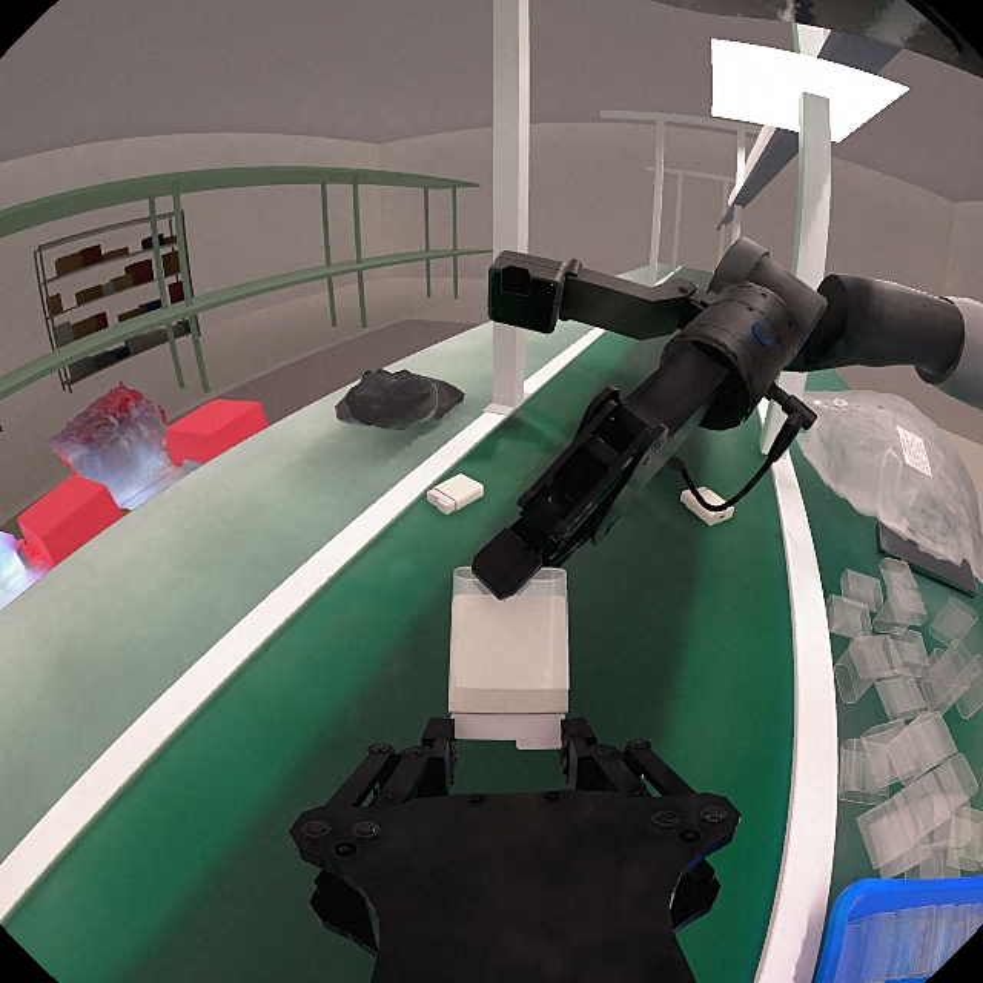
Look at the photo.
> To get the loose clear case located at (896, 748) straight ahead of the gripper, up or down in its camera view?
Down.
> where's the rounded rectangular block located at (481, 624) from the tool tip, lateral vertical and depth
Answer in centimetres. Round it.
1 cm to the left, 4 cm up, 1 cm forward.
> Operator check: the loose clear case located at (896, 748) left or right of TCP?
Right.
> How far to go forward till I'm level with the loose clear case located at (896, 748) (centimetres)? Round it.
Around 5 cm.
